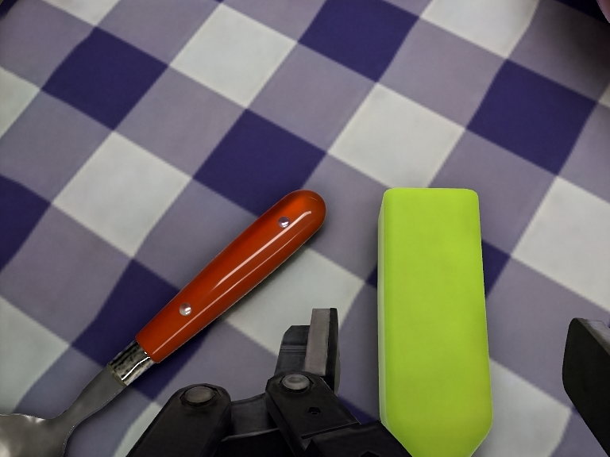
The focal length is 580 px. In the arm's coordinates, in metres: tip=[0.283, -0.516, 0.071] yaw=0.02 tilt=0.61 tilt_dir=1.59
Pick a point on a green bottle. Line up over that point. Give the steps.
Green bottle: pixel (413, 303)
Where the gripper would land: (432, 346)
Error right in the image ≈ -0.006 m
Error up in the image ≈ 0.014 m
Image right, in the arm's axes = (cos(yaw), sin(yaw)) = (cos(0.02), sin(0.02)) = (1.000, 0.020)
Image up, in the arm's axes = (-sin(yaw), cos(yaw)) = (-0.020, 1.000)
Move = error right × image right + error up × image up = -0.006 × (1.000, 0.020) + 0.014 × (-0.020, 1.000) = (-0.006, 0.014) m
New position = tip + move = (0.283, -0.516) + (-0.006, 0.014) = (0.277, -0.502) m
Length of the move = √((-0.006)² + 0.014²) = 0.015 m
Lined up before moving (within 0.02 m)? 0.015 < 0.02, so yes
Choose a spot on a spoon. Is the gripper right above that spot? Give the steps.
Spoon: pixel (165, 331)
Where the gripper would land: (432, 346)
Error right in the image ≈ -0.095 m
Error up in the image ≈ 0.004 m
Image right, in the arm's axes = (cos(yaw), sin(yaw)) = (cos(0.02), sin(0.02)) = (1.000, 0.020)
Image up, in the arm's axes = (-sin(yaw), cos(yaw)) = (-0.020, 1.000)
Move = error right × image right + error up × image up = -0.095 × (1.000, 0.020) + 0.004 × (-0.020, 1.000) = (-0.095, 0.002) m
New position = tip + move = (0.283, -0.516) + (-0.095, 0.002) = (0.188, -0.514) m
Length of the move = √((-0.095)² + 0.002²) = 0.095 m
Lined up (within 0.02 m)? 0.095 ≥ 0.02, so no
